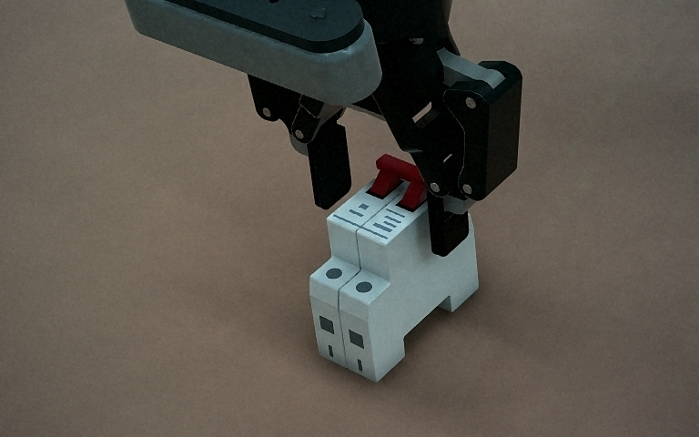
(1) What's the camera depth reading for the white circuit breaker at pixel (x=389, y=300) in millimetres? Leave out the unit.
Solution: 885
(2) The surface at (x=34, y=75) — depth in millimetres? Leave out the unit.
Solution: 1140
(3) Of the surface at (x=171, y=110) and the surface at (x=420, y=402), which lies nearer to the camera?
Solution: surface at (x=420, y=402)
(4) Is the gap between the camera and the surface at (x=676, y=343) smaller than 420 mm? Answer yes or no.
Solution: No.
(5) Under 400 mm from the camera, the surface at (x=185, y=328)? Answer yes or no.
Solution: No.
